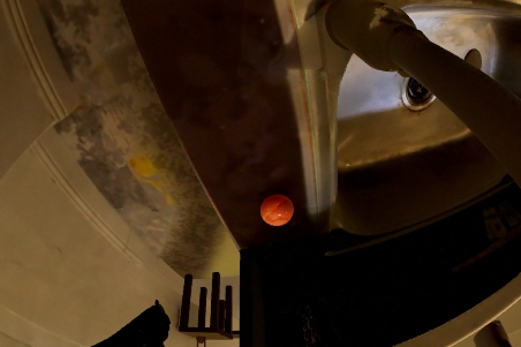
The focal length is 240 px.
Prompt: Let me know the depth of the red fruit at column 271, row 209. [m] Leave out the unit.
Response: 0.268

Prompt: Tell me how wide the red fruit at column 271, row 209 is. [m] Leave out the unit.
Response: 0.039

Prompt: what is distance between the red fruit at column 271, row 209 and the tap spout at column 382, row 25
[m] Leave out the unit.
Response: 0.217

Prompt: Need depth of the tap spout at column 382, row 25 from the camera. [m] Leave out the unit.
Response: 0.108

